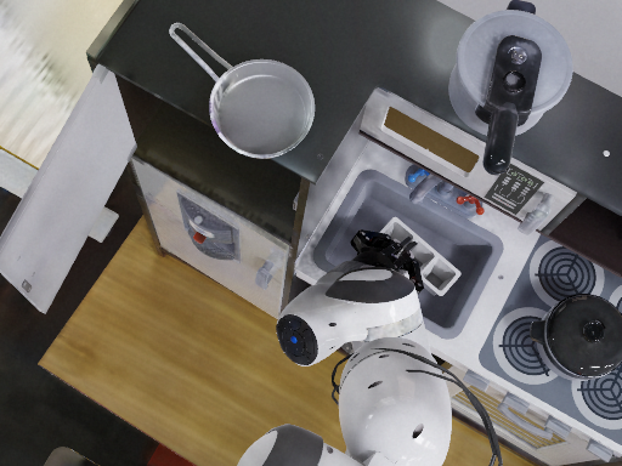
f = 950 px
* **depth excess of the black lid seen at (584,322) over the point at (380,437):** 0.53 meters.
* **lens-to-point at (529,428) distance:** 1.52 meters.
* **nearer of the point at (471,244) and the point at (3,260):** The point at (3,260).
* **camera-to-light grey door seen at (43,256) distance:** 1.21 meters.
* **estimated depth of the silver frying pan seen at (259,98):** 1.13 meters.
